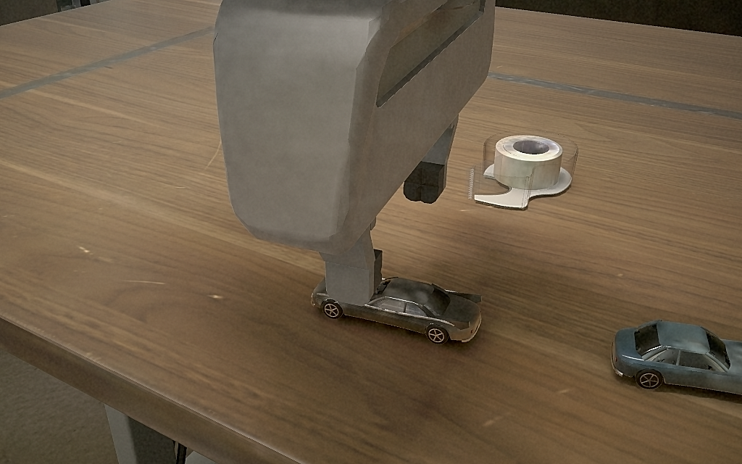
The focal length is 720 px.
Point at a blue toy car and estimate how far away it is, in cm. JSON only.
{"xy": [675, 353], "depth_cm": 29.1}
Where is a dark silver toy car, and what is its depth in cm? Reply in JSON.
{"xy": [458, 319], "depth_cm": 32.1}
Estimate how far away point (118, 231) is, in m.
0.41
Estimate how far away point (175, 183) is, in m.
0.47
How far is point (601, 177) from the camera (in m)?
0.47
